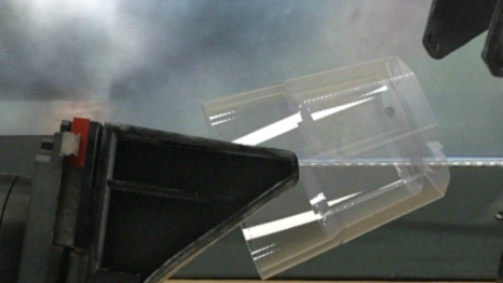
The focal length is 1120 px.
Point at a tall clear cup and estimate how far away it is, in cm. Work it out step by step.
Pixel: (384, 119)
Opposite edges: (305, 75), (359, 235)
Size in the image = √((359 − 305)² + (235 − 75)²) = 169 px
True size ≈ 7.4 cm
Distance = focal length × true size / size in the image = 1120 × 7.4 / 169 = 49.0 cm
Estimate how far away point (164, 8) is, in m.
1.159
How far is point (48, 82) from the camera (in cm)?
108.6
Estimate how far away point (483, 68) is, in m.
1.035
